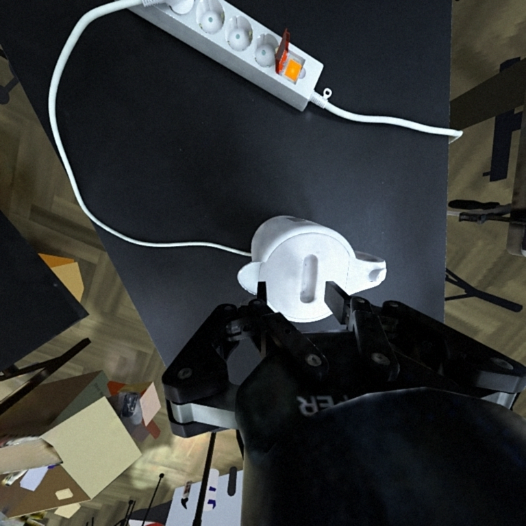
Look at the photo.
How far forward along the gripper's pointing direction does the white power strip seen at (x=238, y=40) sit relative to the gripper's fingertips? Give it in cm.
About 19.9 cm

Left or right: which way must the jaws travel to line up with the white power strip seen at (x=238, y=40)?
Left

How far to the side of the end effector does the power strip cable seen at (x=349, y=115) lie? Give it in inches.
Right 4.8 in

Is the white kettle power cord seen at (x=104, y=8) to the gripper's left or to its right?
Left

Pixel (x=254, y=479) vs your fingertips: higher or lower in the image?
Lower

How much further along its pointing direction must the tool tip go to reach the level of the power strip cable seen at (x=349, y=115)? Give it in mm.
About 206 mm

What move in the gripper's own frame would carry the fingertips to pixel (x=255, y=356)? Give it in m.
Left 0.042 m; down 0.282 m; forward 0.215 m

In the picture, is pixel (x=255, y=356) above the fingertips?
No

